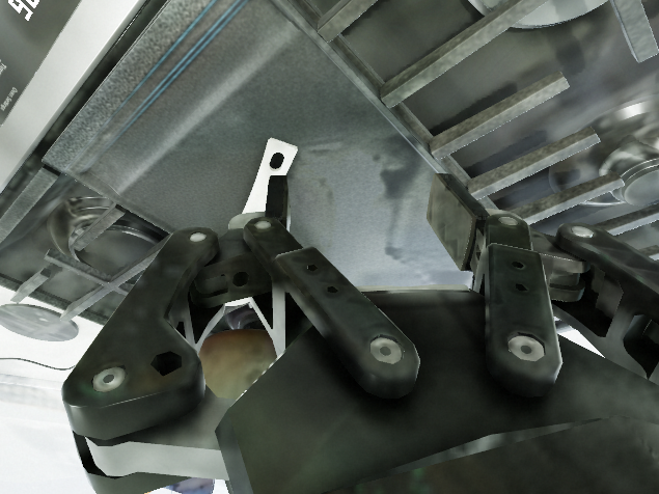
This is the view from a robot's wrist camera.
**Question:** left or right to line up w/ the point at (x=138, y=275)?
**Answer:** left

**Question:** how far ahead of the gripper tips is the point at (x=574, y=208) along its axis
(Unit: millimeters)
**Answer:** 192

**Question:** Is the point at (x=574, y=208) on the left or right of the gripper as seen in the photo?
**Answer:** right

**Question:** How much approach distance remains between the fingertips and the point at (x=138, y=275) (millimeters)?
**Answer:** 275

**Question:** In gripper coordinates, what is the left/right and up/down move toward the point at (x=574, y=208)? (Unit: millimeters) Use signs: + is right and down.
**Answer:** 255, 114

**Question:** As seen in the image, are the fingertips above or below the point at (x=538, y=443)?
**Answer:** above

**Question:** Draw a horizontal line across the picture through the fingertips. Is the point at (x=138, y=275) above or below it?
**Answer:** below

